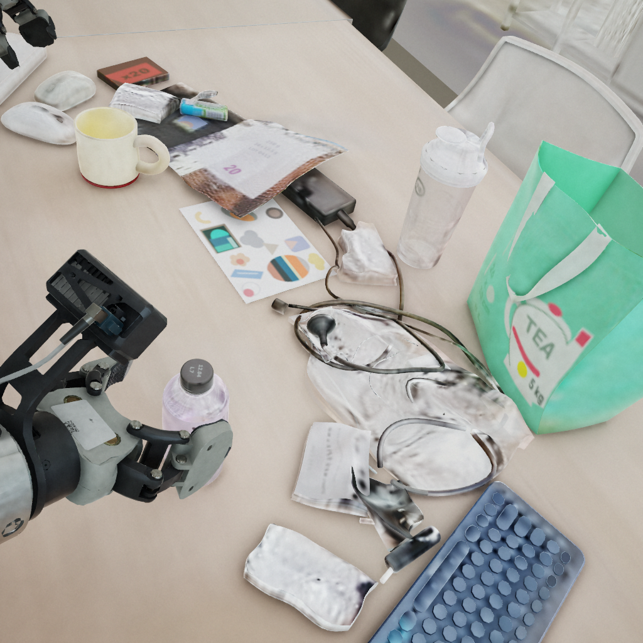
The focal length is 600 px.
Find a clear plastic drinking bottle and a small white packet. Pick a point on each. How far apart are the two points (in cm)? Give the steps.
Clear plastic drinking bottle: at (436, 226), depth ≈ 88.4 cm
Small white packet: at (345, 446), depth ≈ 68.6 cm
Offset in the image plane ≈ 31.4 cm
Depth offset = 88.4 − 68.6 = 19.8 cm
Distance = √(offset in the image plane² + depth offset²) = √(31.4² + 19.8²) = 37.1 cm
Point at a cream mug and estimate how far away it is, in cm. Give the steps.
Location: (103, 133)
Edges: (77, 150), (158, 139)
Size in pixels = √((158 − 77)² + (150 − 139)²) = 82 px
Actual size ≈ 12.3 cm
Depth = focal length × actual size ÷ size in pixels = 600 × 12.3 ÷ 82 = 90.0 cm
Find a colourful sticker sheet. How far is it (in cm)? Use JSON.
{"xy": [272, 240], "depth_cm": 93.8}
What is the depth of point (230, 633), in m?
0.568
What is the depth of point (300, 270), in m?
0.903
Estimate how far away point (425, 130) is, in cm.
124.5
